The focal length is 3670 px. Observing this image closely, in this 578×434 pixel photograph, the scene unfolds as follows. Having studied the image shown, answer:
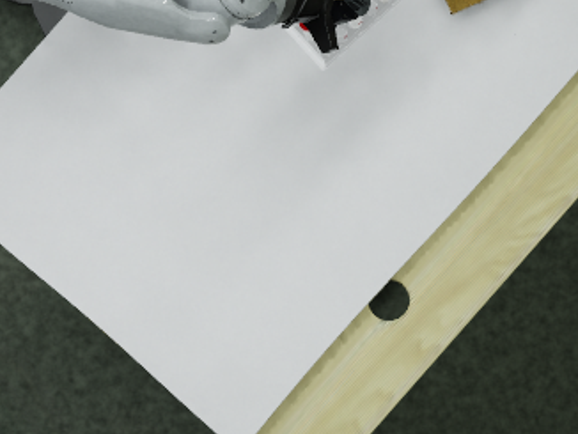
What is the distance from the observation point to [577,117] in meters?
4.343

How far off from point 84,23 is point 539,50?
1.772ft

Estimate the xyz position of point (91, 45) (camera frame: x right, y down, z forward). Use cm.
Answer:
(-23.4, -20.4, 434.6)

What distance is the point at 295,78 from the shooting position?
4.337m

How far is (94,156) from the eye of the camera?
4331mm

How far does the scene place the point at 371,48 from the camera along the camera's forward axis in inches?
170.84

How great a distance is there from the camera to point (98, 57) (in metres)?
4.344

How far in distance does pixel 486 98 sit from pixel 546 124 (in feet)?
0.260

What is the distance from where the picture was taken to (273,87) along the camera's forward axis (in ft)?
14.227

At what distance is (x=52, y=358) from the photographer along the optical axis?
491.1 cm

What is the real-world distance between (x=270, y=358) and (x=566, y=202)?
39.5 centimetres

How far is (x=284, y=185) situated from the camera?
432.3cm

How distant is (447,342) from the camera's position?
4320 mm

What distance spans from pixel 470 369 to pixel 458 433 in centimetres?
8.6

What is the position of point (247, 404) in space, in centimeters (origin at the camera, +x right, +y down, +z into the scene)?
(-4.9, 22.0, 429.7)

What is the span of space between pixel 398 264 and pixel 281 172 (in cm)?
17.5

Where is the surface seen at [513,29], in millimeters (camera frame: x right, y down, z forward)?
(265, -222, 4338)
